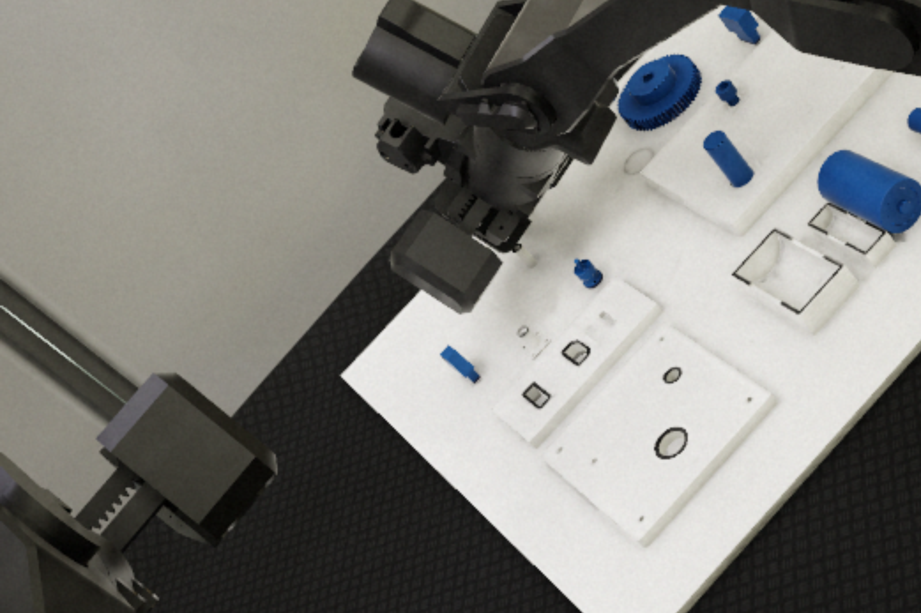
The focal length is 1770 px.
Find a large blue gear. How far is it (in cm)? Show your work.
Position in the image: (669, 78)
Endpoints: (627, 123), (690, 60)
Size in pixels = √((690 - 627)² + (123 - 60)²) = 89 px
True size ≈ 6.2 cm
Depth = focal length × true size / size in pixels = 1770 × 6.2 / 89 = 123.3 cm
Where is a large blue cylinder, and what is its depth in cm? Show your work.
Position in the image: (900, 207)
Endpoints: (822, 166), (920, 215)
Size in pixels = √((920 - 822)² + (215 - 166)²) = 110 px
True size ≈ 6.6 cm
Depth = focal length × true size / size in pixels = 1770 × 6.6 / 110 = 106.2 cm
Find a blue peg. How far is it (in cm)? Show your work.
Position in the image: (739, 168)
Endpoints: (709, 134), (747, 183)
Size in pixels = √((747 - 709)² + (183 - 134)²) = 62 px
True size ≈ 4.0 cm
Depth = focal length × true size / size in pixels = 1770 × 4.0 / 62 = 114.2 cm
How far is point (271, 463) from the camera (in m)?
0.69
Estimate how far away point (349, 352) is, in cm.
125.9
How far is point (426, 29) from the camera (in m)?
1.00
